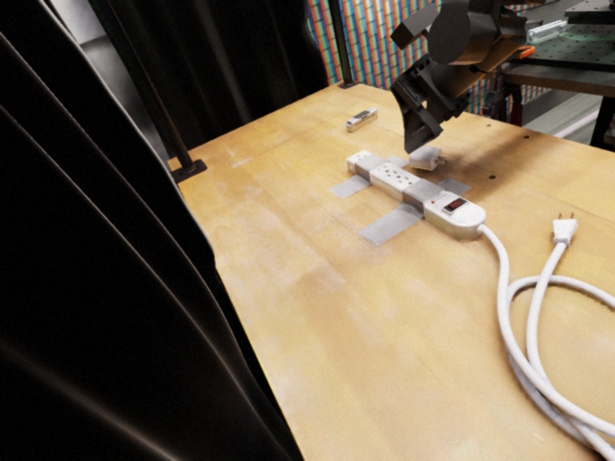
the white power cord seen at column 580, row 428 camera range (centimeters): 27.0
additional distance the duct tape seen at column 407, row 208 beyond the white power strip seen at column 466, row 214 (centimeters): 7.8
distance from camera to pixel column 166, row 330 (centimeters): 25.6
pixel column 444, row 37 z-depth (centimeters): 39.3
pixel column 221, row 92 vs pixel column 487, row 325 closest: pixel column 487, row 325
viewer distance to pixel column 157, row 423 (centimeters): 24.5
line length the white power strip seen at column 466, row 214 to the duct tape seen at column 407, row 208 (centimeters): 9.6
